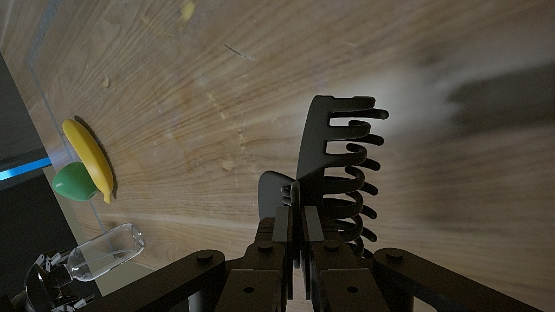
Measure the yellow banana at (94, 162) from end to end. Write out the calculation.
Physical size ≈ 15.2 cm
Edges: (69, 118), (111, 191)
Apparent size = √((111 - 69)² + (191 - 118)²) = 84 px
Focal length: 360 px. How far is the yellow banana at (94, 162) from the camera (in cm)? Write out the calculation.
Depth = focal length · physical size / apparent size = 360 · 15.2 / 84 = 65.1 cm
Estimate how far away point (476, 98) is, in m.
0.181
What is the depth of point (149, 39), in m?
0.381
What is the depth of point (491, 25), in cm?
16.6
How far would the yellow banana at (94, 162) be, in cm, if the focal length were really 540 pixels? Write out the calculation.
Depth = focal length · physical size / apparent size = 540 · 15.2 / 84 = 97.7 cm
